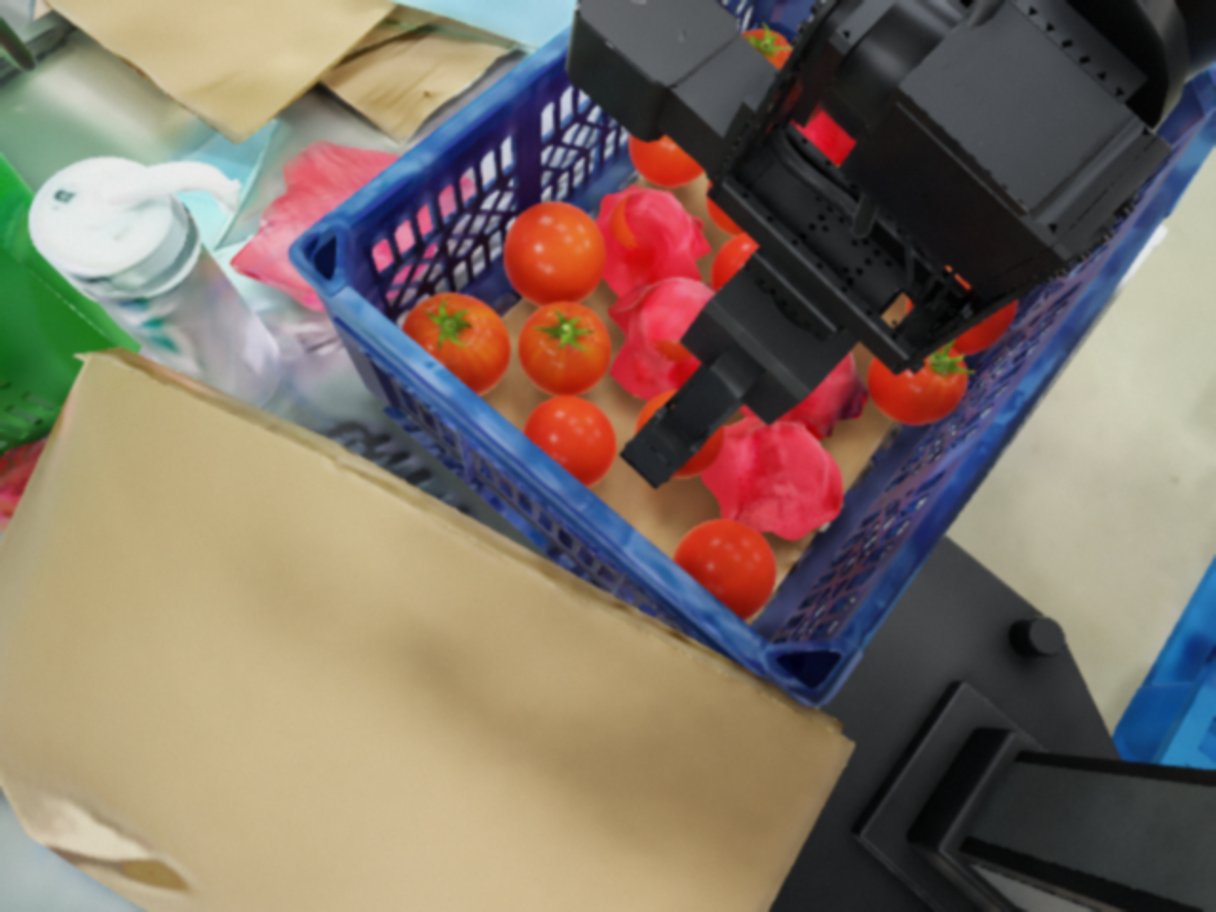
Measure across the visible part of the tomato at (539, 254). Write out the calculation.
Actual size ≈ 6.8 cm
Endpoints: (503, 258), (603, 248)
Size in pixels = √((603 - 503)² + (258 - 248)²) = 100 px
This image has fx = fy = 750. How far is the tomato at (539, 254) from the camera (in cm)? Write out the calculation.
Depth = focal length × actual size / size in pixels = 750 × 6.8 / 100 = 51.0 cm
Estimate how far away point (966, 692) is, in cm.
98.8
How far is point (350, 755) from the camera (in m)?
0.385
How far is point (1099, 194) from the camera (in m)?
0.191
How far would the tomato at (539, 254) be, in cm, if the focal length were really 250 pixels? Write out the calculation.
Depth = focal length × actual size / size in pixels = 250 × 6.8 / 100 = 17.0 cm
